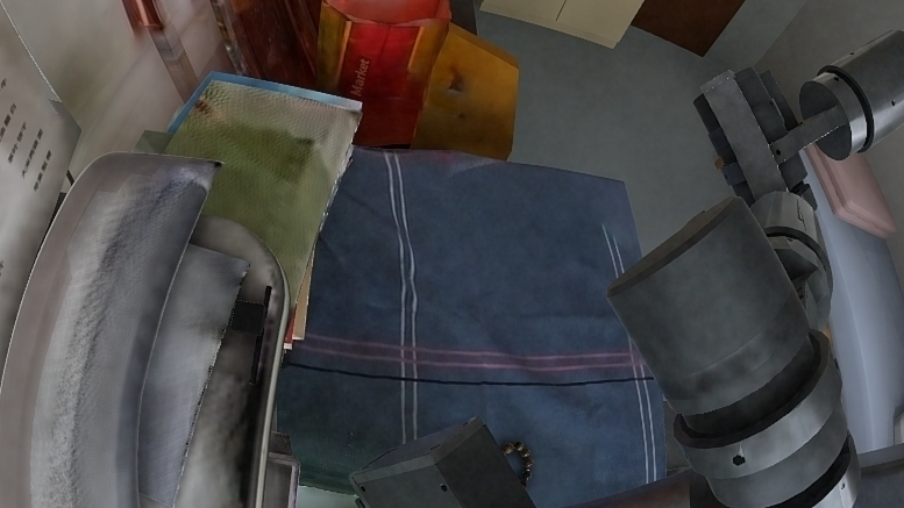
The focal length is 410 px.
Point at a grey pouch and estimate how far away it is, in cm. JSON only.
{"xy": [128, 279], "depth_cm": 16.1}
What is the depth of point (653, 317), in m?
0.101
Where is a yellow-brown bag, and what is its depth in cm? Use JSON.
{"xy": [481, 72], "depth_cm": 69.7}
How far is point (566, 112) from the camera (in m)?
1.794
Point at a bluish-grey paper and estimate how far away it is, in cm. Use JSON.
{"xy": [163, 396], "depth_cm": 16.2}
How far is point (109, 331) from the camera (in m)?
0.146
